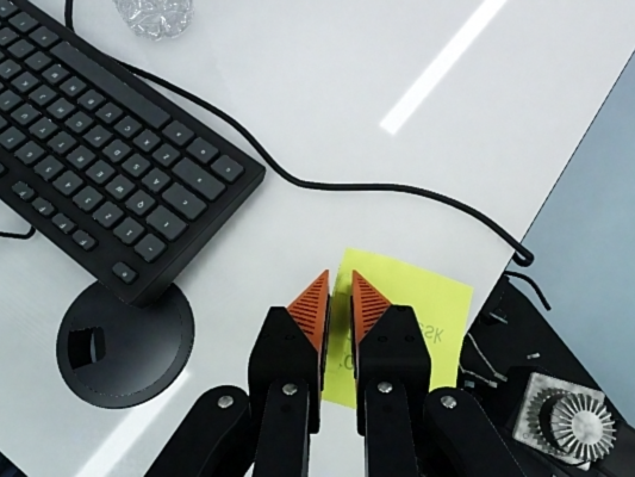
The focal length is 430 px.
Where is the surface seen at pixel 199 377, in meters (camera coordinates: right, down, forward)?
(-0.077, 0.091, 0.287)

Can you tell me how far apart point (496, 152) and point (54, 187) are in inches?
12.56

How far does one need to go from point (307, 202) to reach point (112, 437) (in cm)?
20.0

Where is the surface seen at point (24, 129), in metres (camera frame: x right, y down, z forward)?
(-0.207, -0.077, 0.316)

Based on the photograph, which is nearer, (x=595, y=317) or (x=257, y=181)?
(x=257, y=181)

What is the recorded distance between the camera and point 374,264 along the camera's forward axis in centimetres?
21.7

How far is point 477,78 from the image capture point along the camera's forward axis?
34.8 cm

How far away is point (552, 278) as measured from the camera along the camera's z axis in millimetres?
1075

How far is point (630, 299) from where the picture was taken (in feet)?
3.445

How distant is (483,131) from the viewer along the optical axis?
333 millimetres

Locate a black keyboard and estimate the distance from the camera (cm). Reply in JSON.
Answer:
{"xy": [86, 127], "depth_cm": 31.6}

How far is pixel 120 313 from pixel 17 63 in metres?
0.207

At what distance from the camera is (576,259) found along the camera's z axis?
1087 millimetres

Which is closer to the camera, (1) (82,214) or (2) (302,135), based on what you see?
(1) (82,214)

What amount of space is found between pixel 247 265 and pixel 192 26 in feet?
0.712

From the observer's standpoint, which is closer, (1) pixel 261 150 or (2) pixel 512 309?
(1) pixel 261 150

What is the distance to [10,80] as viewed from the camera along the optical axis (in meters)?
0.331

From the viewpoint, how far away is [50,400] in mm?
287
